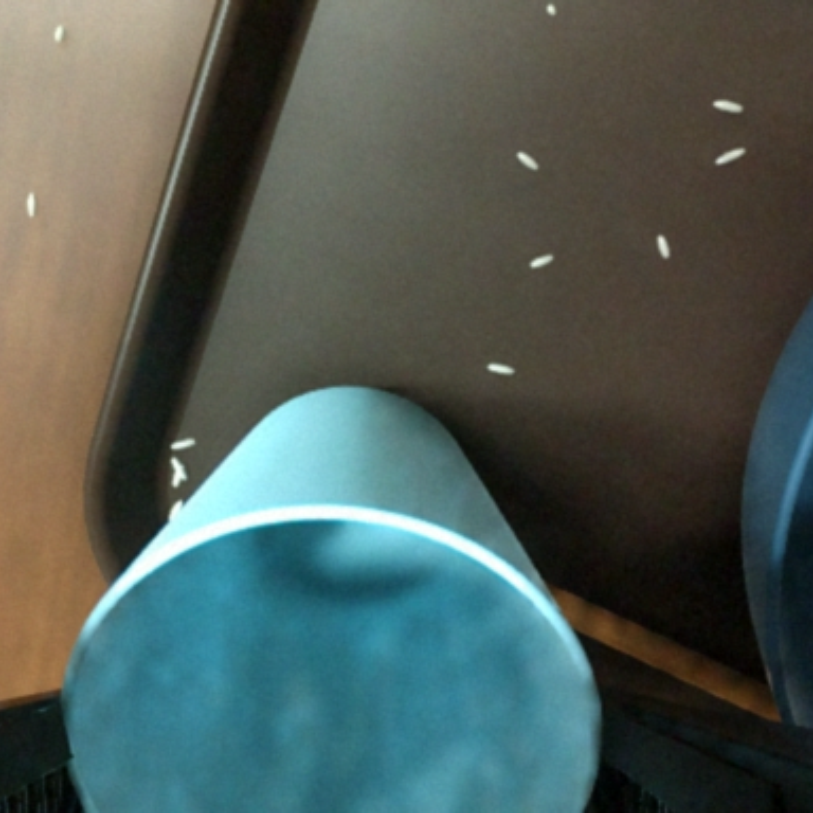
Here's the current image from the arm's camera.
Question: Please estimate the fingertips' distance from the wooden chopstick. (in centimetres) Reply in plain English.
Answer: It's 13.0 cm.

